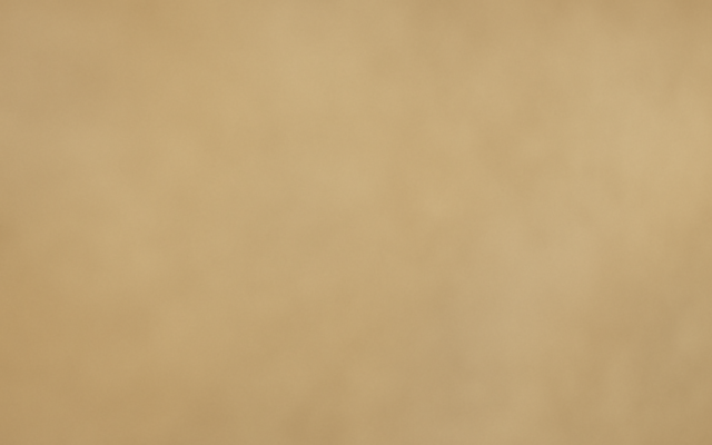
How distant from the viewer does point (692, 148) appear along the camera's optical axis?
0.614 metres

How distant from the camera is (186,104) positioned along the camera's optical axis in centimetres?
48.5

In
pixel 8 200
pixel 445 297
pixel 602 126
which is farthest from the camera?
pixel 602 126

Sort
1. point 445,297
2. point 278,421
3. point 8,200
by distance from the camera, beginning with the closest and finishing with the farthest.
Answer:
1. point 8,200
2. point 278,421
3. point 445,297

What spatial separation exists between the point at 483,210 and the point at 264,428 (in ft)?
0.516

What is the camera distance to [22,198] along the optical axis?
0.456m

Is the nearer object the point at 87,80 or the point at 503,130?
the point at 87,80

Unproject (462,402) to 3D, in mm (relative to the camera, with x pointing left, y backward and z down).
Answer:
(-55, -556, 93)

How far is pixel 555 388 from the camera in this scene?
0.582 m

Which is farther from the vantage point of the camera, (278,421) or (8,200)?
(278,421)

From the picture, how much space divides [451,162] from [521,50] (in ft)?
0.235

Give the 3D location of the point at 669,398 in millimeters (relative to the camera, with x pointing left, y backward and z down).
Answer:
(-179, -616, 101)

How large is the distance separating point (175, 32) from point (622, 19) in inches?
9.88

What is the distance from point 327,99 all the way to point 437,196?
0.077 m

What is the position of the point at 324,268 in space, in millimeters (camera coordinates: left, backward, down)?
(15, -518, 22)

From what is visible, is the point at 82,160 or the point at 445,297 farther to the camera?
the point at 445,297

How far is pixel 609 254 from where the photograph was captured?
1.943 feet

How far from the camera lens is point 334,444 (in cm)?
52.6

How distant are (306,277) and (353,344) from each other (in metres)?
0.042

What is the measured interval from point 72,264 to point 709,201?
36.2 centimetres

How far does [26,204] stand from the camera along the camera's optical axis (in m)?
0.457

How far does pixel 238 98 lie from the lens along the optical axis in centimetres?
49.5

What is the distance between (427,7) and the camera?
535mm
